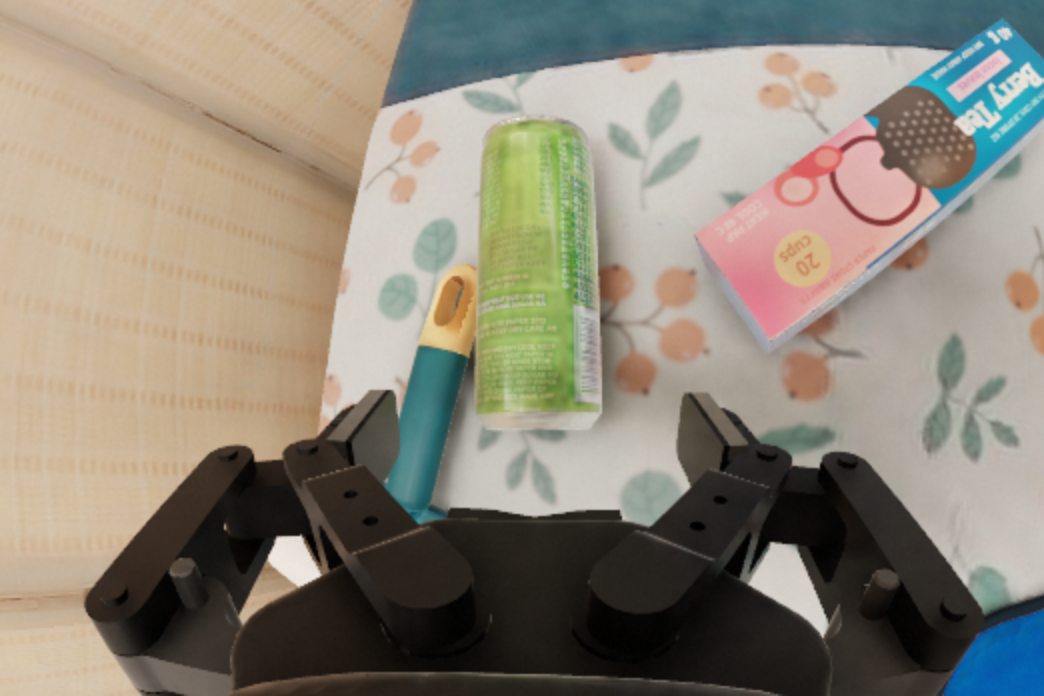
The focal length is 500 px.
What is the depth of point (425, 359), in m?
0.259
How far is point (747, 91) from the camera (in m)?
0.227
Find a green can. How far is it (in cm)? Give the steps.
Position in the image: (549, 153)
Edges: (476, 272), (597, 272)
Span in the image = 597 - 476 = 121 px
Actual span ≈ 5.4 cm
Depth = focal length × actual span / span in the image = 500 × 5.4 / 121 = 22.3 cm
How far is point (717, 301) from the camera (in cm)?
22.2
